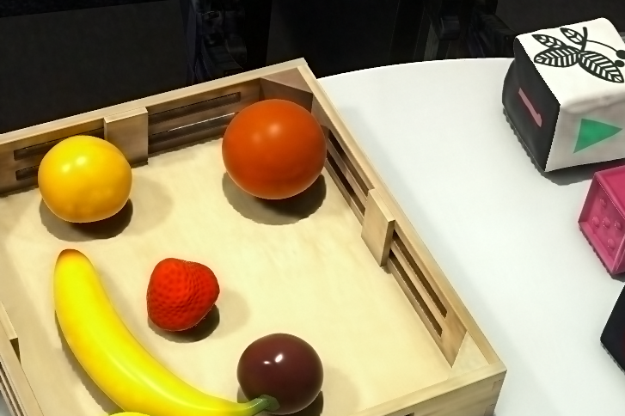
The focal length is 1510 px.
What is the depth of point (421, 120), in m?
1.153
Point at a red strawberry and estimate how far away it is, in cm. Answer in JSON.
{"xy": [190, 302], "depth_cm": 96.6}
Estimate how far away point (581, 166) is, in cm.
114.9
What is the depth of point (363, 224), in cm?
105.4
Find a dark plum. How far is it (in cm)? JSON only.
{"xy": [286, 355], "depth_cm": 93.3}
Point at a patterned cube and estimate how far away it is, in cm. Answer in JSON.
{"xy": [547, 86], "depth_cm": 108.6}
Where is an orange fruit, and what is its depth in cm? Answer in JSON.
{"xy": [286, 137], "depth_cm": 102.5}
